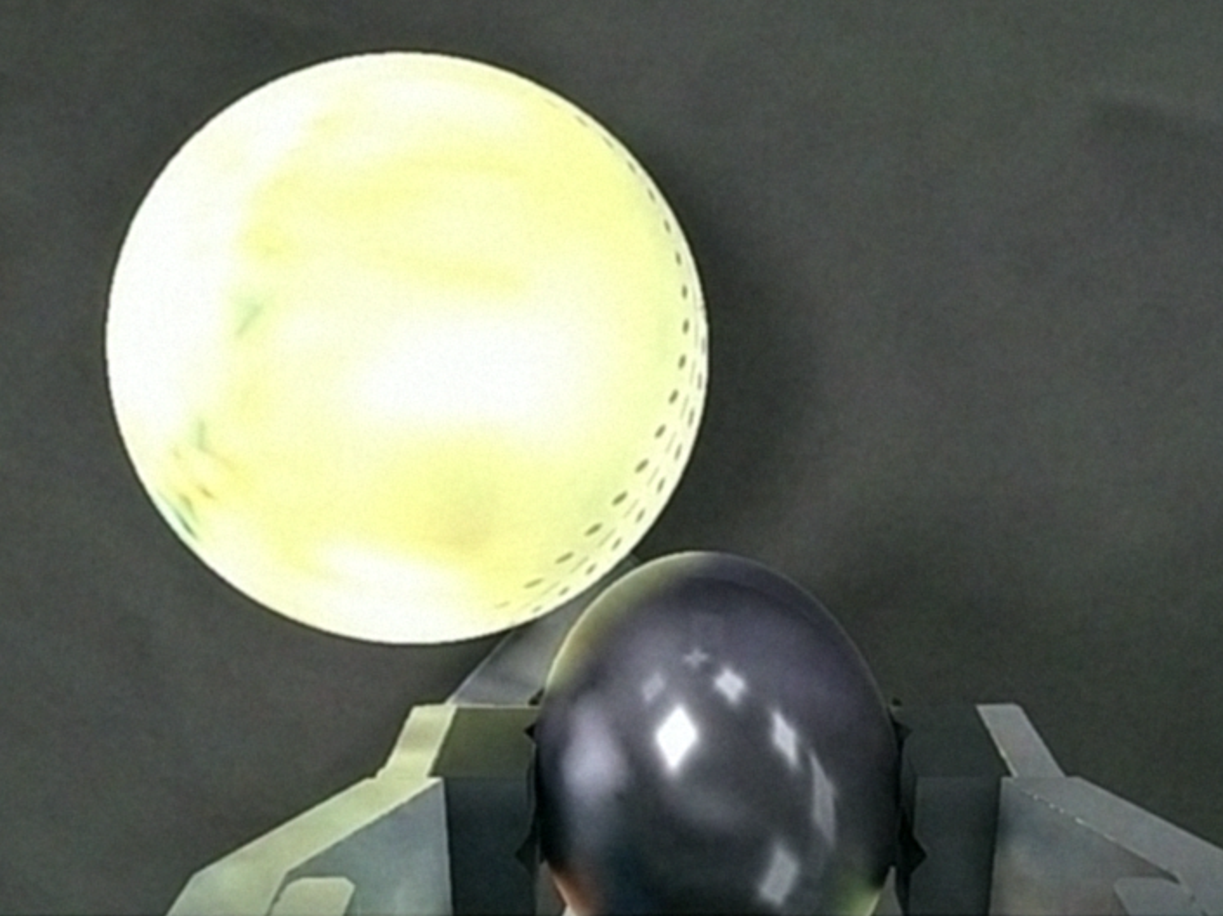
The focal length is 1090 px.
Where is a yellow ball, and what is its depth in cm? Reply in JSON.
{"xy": [384, 373], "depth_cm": 13.4}
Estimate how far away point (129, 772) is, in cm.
27.5
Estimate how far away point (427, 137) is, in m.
0.141
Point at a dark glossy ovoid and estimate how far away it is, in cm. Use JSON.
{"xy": [758, 706], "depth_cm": 9.9}
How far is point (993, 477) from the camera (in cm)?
23.9
